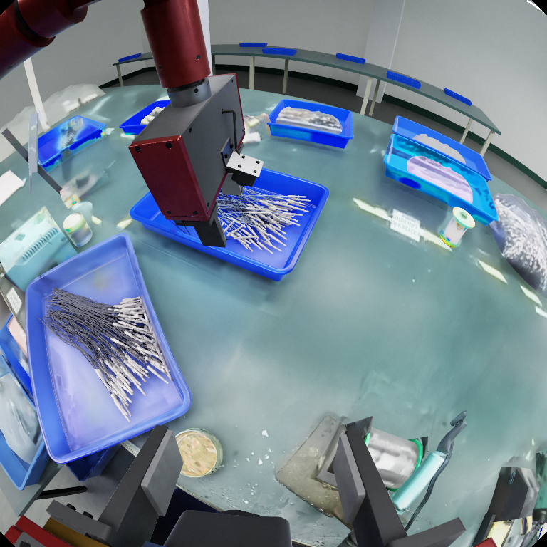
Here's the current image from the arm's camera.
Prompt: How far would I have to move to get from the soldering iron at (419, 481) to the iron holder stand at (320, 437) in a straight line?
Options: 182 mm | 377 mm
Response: 182 mm

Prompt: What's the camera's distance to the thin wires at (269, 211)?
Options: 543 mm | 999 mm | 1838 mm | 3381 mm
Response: 543 mm

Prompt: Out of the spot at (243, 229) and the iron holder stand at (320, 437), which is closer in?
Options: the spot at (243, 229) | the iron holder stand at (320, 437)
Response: the iron holder stand at (320, 437)

